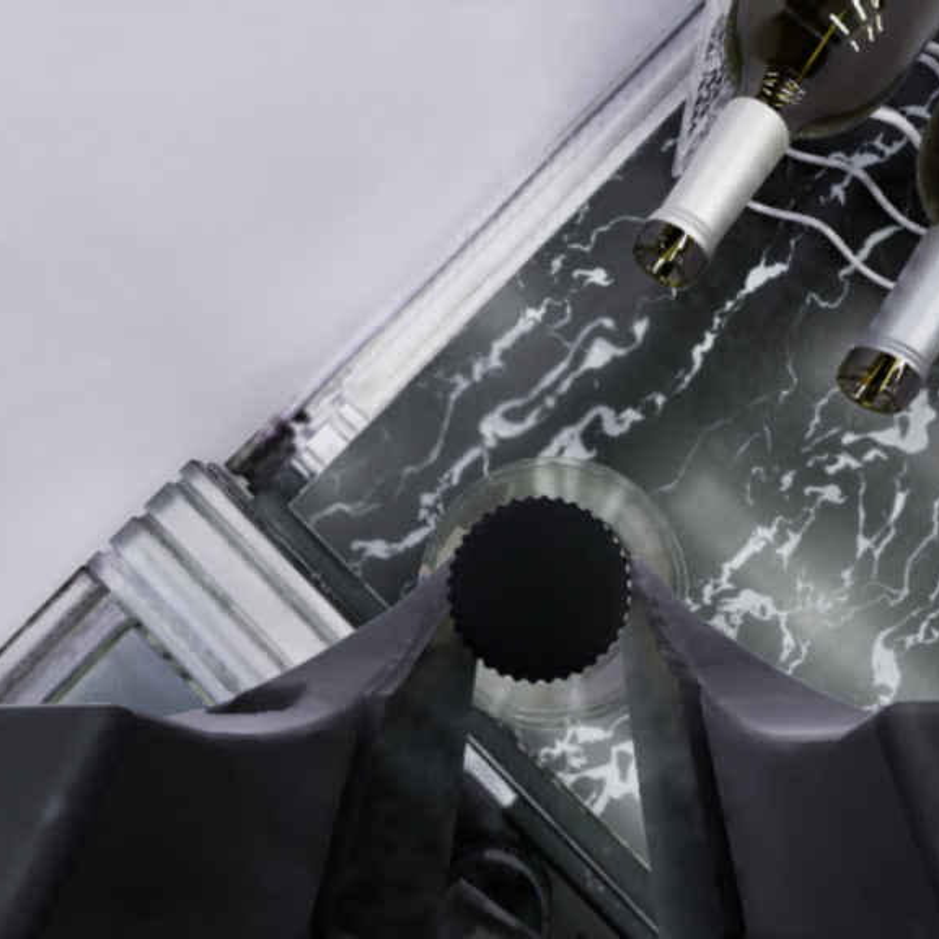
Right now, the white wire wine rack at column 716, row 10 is 262 mm from the gripper tips.
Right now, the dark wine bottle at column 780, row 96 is 203 mm from the gripper tips.
